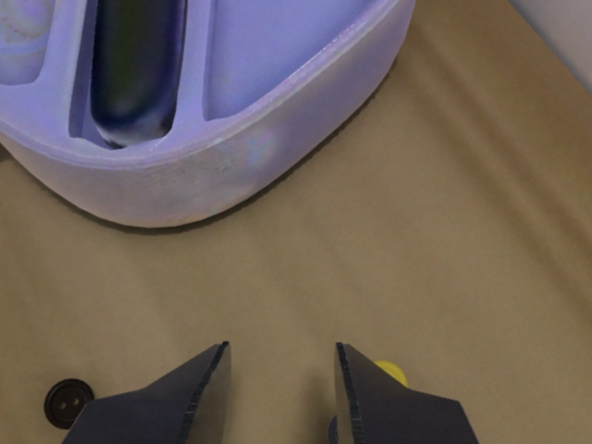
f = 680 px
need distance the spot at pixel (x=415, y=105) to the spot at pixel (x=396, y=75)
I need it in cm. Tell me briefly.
Estimated: 1.1cm.
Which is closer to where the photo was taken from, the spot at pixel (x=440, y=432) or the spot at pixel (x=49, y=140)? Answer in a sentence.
That's the spot at pixel (x=440, y=432).
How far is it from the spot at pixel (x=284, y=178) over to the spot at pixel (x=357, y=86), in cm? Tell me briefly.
roughly 3.1cm
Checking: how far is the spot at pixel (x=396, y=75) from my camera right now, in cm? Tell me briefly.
Estimated at 19.2cm.
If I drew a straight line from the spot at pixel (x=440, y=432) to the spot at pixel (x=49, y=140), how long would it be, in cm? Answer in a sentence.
That's roughly 10.0cm.
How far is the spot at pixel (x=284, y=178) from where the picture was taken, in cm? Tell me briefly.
Looks like 18.0cm.
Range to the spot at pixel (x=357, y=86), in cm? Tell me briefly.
16.6cm.
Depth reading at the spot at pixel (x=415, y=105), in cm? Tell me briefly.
18.8cm, roughly.
